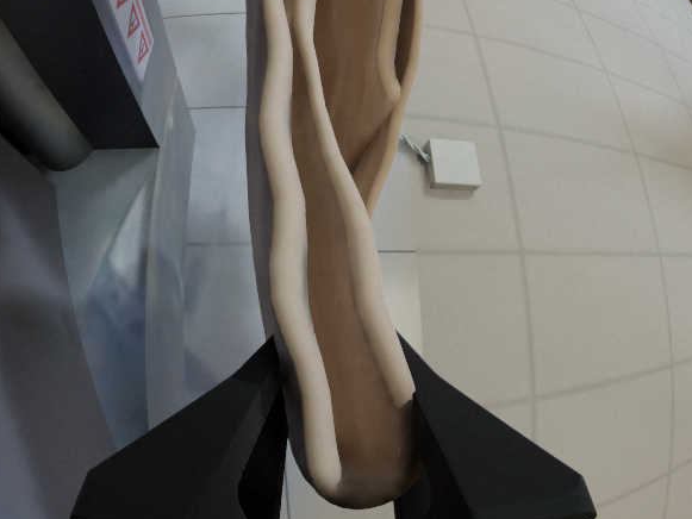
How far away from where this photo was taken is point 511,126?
0.70 m

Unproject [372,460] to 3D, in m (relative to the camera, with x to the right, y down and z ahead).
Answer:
(0.006, 0.050, 0.090)

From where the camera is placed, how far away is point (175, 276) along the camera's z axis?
43.6 cm

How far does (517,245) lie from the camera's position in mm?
644

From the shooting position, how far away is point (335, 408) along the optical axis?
0.14 metres

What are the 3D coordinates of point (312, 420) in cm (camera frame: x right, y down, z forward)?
(-0.6, 3.1, 7.1)

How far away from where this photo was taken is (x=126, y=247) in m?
0.33

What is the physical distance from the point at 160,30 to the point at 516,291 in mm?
628

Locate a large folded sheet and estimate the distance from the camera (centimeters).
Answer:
[353, 419], 11.7 centimeters

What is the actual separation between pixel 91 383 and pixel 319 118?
339 mm

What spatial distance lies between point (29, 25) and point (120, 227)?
207 millimetres

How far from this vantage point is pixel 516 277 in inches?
24.79

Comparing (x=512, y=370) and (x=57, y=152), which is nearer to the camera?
(x=57, y=152)

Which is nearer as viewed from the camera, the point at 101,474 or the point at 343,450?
the point at 101,474

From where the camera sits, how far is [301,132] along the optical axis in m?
0.09

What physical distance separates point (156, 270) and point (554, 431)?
65.6 cm

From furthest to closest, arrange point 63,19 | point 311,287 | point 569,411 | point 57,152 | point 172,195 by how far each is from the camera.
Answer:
point 569,411, point 172,195, point 57,152, point 63,19, point 311,287

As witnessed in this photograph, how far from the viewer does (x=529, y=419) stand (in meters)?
0.58
